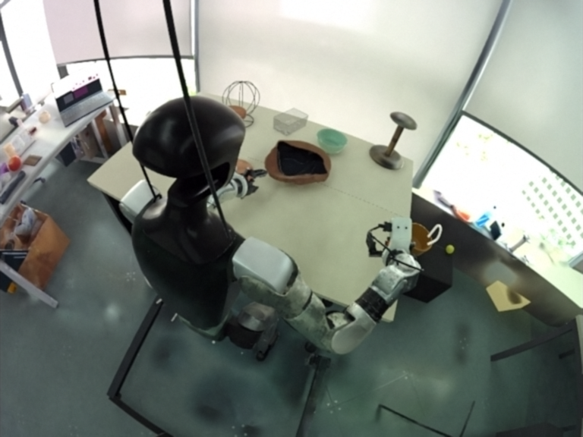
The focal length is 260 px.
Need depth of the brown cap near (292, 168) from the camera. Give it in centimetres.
94.1
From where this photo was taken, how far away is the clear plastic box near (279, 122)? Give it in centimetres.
105.2
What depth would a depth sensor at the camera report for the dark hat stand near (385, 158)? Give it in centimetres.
106.2
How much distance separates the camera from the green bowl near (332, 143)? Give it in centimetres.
108.2
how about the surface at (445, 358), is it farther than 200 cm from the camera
No.
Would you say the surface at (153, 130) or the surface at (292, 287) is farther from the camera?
surface at (292, 287)
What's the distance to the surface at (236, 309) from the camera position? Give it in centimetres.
135.8
